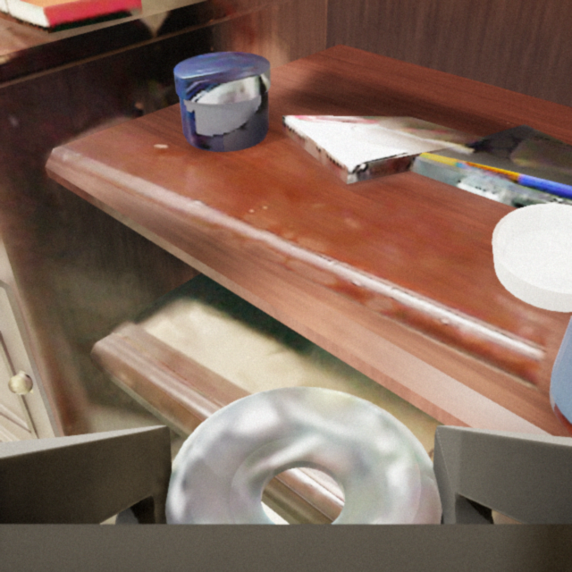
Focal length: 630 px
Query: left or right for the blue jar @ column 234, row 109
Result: Left
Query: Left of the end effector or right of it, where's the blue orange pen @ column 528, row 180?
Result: Right
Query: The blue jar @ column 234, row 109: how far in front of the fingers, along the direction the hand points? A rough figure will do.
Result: 40 centimetres
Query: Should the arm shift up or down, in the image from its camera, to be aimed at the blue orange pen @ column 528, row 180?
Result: Up
